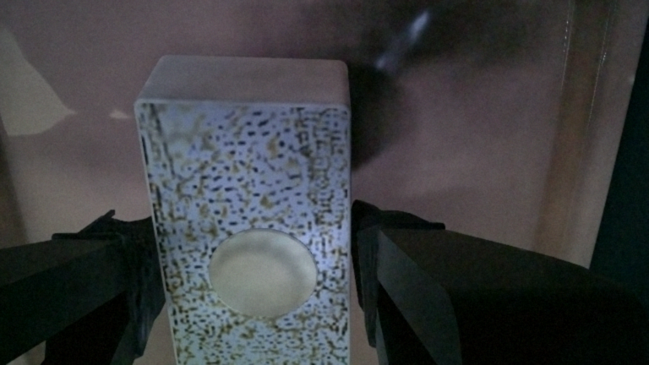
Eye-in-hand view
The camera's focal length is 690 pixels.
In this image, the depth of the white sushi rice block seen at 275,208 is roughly 0.123 m.
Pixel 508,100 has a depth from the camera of 0.157 m.
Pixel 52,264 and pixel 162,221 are 0.030 m apart.
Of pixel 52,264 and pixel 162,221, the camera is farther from pixel 162,221.
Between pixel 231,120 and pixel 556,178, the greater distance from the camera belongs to pixel 556,178.
